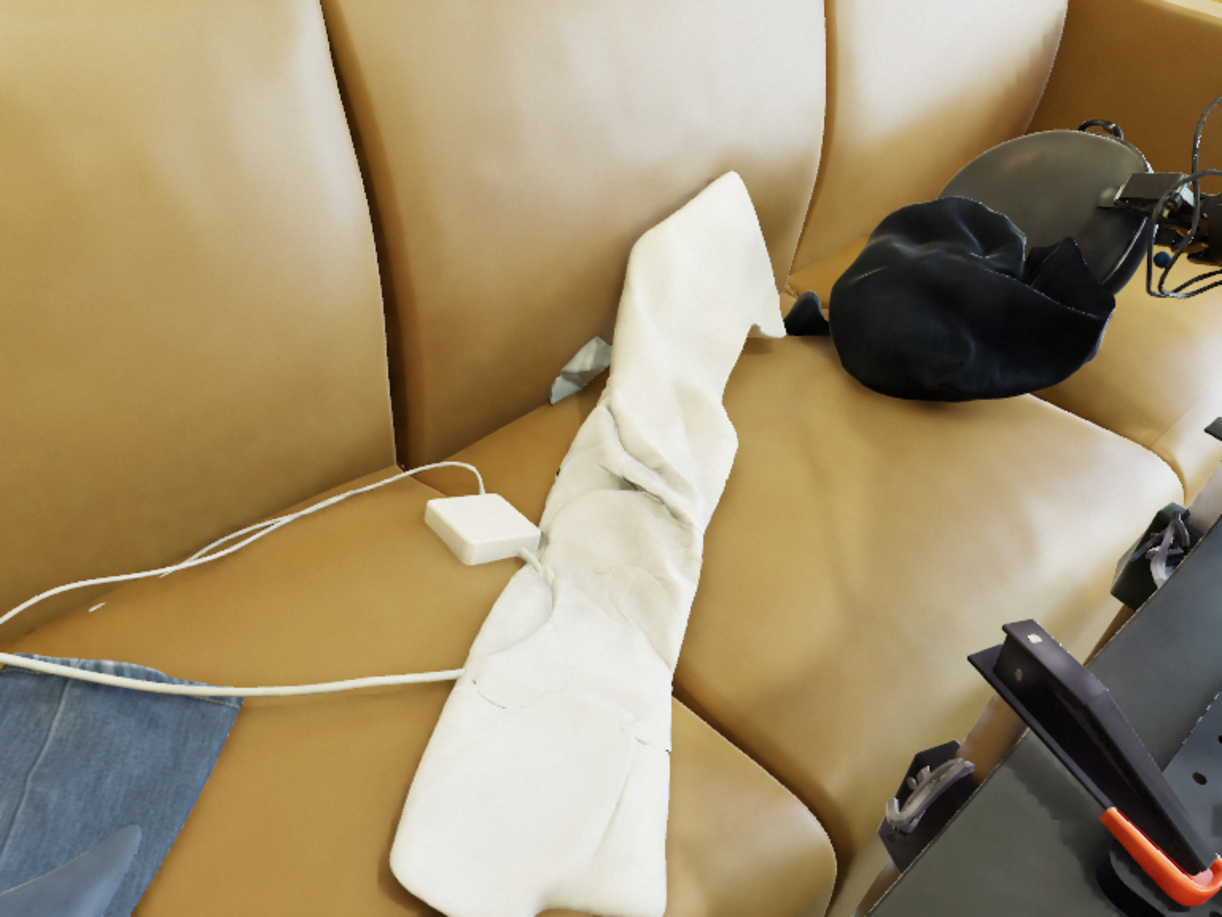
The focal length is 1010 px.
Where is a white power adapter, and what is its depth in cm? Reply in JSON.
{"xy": [471, 540], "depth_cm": 81.0}
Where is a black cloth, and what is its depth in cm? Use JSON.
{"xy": [928, 309], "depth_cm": 98.5}
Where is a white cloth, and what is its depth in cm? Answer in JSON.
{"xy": [575, 801], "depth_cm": 62.2}
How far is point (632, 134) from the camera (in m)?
0.93
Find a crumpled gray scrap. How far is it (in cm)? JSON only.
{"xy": [583, 368], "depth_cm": 101.1}
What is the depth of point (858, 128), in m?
1.19
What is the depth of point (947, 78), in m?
1.25
